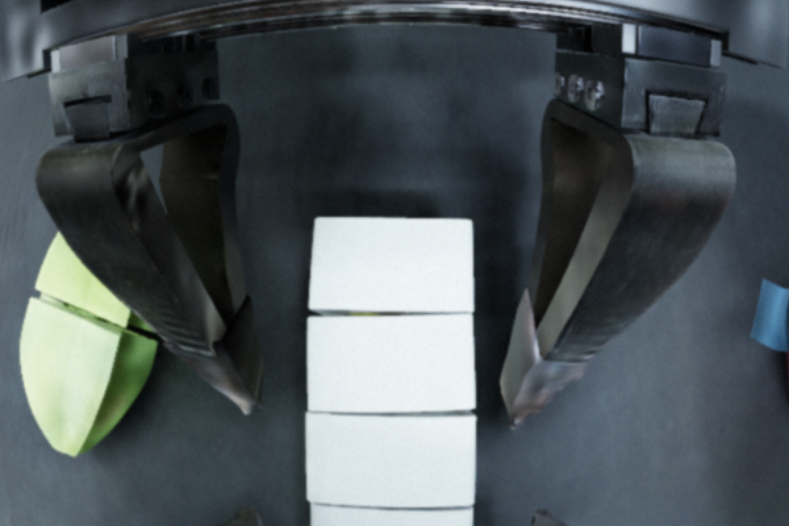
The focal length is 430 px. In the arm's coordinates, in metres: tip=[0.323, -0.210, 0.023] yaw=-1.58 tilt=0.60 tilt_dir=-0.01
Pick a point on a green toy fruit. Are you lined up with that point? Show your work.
Green toy fruit: pixel (65, 400)
Spot straight below the gripper: (395, 491)
Offset right in the image ≈ -0.099 m
Offset up in the image ≈ 0.022 m
Image right, in the arm's axes = (cos(yaw), sin(yaw)) = (cos(-1.58), sin(-1.58)) = (-0.009, -1.000)
Image up, in the arm's axes = (-sin(yaw), cos(yaw)) = (1.000, -0.009)
Move = offset right × image right + offset up × image up = -0.099 × (-0.009, -1.000) + 0.022 × (1.000, -0.009) = (0.023, 0.099) m
Goal = tip + move = (0.323, -0.210) + (0.023, 0.099) = (0.346, -0.111) m
Length of the move = √(0.023² + 0.099²) = 0.102 m
Lined up (within 0.02 m)? 0.102 ≥ 0.02, so no
